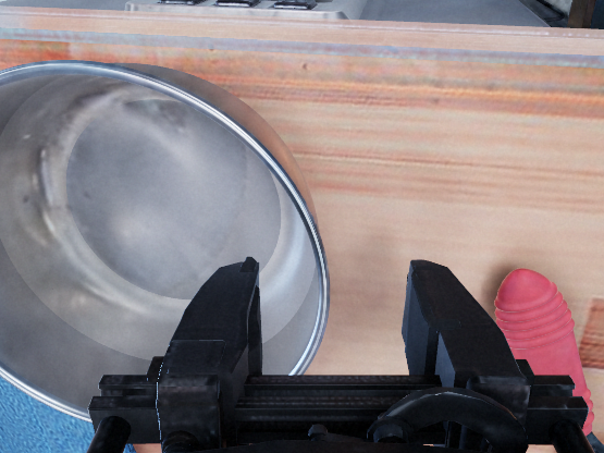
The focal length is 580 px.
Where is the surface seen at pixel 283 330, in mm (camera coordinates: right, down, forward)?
(-6, 34, 192)

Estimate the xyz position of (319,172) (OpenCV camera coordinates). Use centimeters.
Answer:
(0.6, -1.7, 18.8)

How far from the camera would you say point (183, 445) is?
0.365ft

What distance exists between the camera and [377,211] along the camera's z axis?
19.2 cm

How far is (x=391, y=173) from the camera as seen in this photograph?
184 mm

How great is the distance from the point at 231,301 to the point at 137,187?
0.263 feet

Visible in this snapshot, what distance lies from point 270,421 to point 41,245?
0.124 metres

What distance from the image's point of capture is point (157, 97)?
0.594ft

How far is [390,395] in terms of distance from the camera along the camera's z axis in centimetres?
12.3

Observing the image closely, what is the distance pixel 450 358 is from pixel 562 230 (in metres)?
0.092

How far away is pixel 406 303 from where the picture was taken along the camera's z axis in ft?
0.518

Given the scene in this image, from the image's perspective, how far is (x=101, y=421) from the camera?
0.117 m

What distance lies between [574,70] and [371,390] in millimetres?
107

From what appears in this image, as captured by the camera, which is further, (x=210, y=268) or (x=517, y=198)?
(x=210, y=268)

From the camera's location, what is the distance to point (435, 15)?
354 mm

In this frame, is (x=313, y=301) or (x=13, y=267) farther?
(x=13, y=267)

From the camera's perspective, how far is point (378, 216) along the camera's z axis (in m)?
0.192

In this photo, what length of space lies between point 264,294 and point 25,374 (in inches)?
3.17

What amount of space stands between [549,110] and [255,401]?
11.8 cm

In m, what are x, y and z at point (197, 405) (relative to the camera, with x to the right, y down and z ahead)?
(-0.020, 0.034, 0.112)

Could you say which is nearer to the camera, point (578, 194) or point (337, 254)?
point (578, 194)
